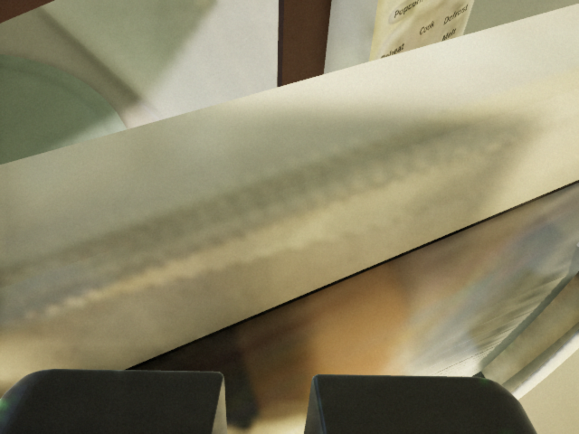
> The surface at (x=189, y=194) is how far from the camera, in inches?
2.9 in
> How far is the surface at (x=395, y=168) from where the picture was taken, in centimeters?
8.2 cm
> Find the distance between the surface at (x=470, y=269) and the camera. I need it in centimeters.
13.3 cm
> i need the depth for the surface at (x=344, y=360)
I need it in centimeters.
14.0 cm
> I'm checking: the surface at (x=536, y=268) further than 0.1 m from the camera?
yes
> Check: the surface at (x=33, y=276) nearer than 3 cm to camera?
no
